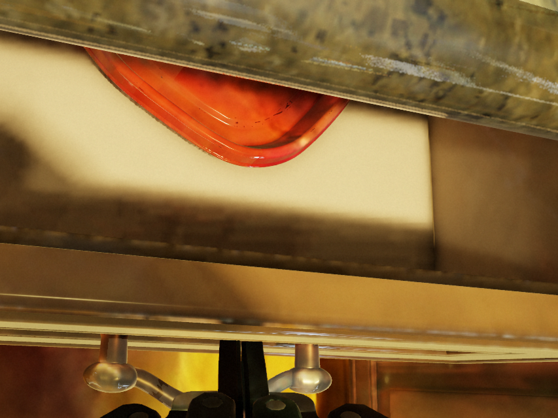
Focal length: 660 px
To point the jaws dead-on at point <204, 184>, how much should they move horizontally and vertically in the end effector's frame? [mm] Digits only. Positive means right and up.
-16, 36
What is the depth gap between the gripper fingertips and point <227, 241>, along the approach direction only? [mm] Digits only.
106
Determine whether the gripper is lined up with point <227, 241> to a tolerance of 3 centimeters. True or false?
True
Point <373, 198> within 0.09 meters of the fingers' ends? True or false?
False
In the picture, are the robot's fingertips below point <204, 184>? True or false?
True
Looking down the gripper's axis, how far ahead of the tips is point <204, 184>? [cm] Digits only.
11.5
